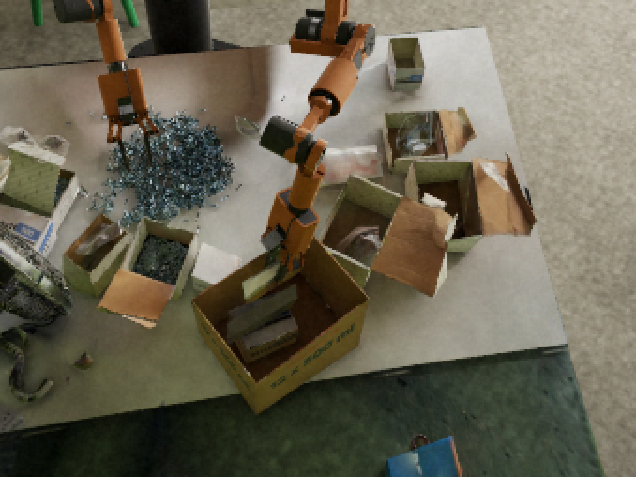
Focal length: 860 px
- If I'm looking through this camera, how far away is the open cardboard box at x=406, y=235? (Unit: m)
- I'd estimate 1.83 m.
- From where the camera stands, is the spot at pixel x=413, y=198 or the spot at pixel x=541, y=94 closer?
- The spot at pixel x=413, y=198 is nearer.
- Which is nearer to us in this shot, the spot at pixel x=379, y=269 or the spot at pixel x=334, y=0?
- The spot at pixel x=334, y=0, it seems.
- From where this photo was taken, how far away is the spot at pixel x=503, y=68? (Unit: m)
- Roughly 3.17 m from the viewpoint.
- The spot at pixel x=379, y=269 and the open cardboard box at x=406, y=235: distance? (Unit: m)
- 0.10 m or so.
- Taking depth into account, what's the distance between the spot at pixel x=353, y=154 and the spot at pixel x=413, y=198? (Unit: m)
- Estimated: 0.19 m.
